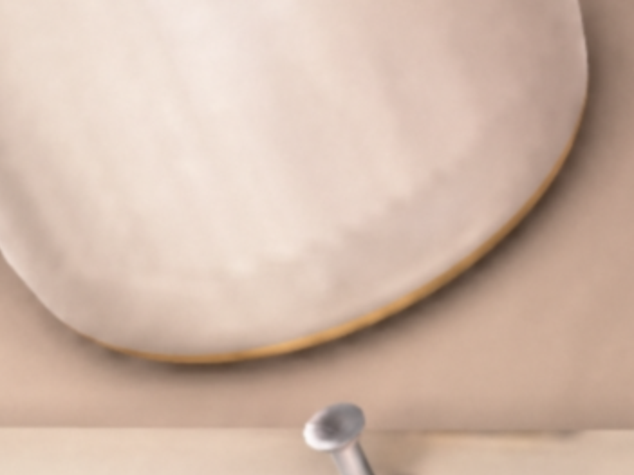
1. Depth to point column 286, row 147, please. Give it in millimetres. Number only.
589
2. Can you tell how far point column 134, row 374 is from the camera (millimetres)? Number only.
624
3. Estimate depth: point column 571, row 215. Give it in millimetres. Number only.
616
4. I need to know if point column 194, row 463 is closer than 1400 millimeters to the camera. (yes/no)
yes
5. distance point column 571, row 215 and point column 293, row 129
Give it in millimetres. Number only.
48
6. Next, the distance between point column 349, row 29 and point column 286, row 147. Give it in millimetres. Number only.
18
7. Could you estimate how far point column 349, row 29 is from the camera (millimetres)? Number only.
584
8. Camera-to-point column 158, row 392 range (millimetres)? Number only.
619
